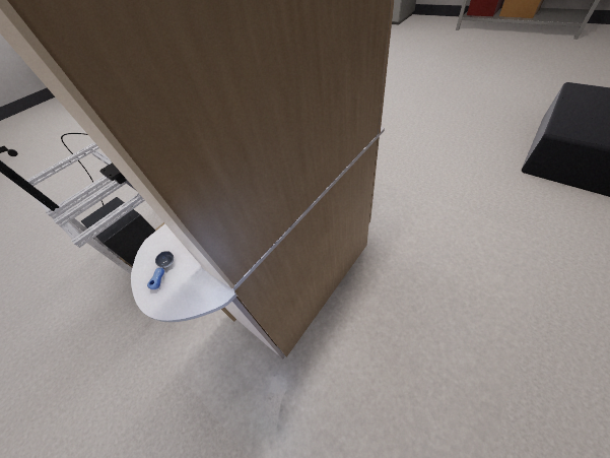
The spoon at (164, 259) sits 57.2 cm from the camera.
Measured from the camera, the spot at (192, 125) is 31.0 cm away.
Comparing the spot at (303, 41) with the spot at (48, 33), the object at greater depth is the spot at (303, 41).
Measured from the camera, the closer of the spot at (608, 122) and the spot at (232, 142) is the spot at (232, 142).
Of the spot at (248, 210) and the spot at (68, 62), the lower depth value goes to the spot at (68, 62).
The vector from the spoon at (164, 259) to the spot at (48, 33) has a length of 44.8 cm.
